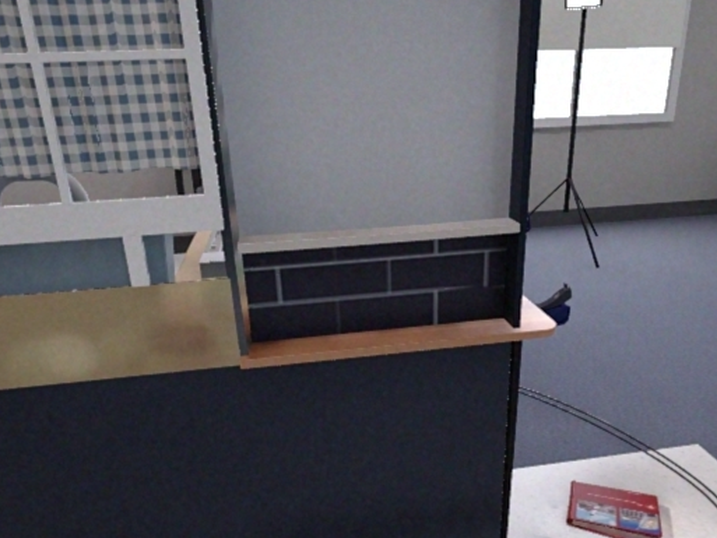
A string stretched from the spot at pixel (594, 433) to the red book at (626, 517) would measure 31 centimetres.
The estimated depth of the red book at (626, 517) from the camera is 102 centimetres.
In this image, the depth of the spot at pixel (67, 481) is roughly 65 centimetres.
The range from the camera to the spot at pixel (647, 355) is 167 centimetres.
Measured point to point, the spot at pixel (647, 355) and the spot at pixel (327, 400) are 139 centimetres apart.
